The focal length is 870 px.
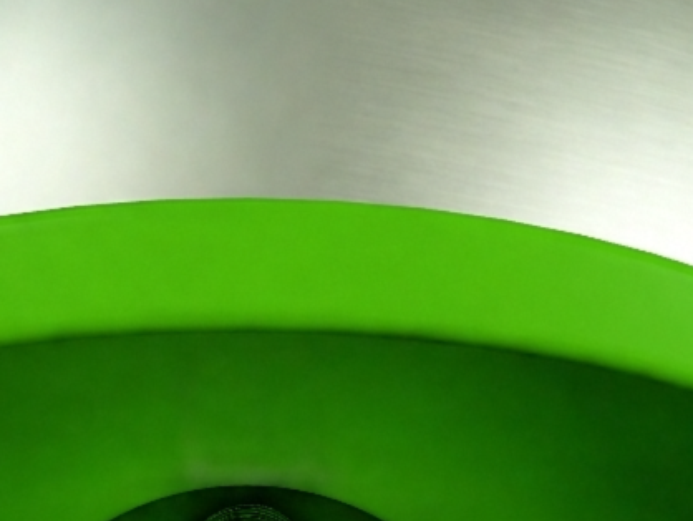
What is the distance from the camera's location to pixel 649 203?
1.429 feet

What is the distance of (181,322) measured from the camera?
67 millimetres

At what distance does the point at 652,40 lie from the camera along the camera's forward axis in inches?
18.15

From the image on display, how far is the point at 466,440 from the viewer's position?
0.124 meters

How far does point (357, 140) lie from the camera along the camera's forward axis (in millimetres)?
426

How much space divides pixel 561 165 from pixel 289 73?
0.475 feet

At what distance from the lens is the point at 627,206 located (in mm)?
434

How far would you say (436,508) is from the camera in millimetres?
244

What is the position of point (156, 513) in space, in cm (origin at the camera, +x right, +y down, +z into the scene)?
(-8.2, 11.1, 36.6)

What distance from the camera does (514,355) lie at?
7.1 cm

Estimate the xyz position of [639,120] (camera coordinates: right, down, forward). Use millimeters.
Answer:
(157, -75, 447)

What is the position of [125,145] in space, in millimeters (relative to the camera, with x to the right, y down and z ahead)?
(-107, -57, 412)

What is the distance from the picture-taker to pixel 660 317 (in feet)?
0.232
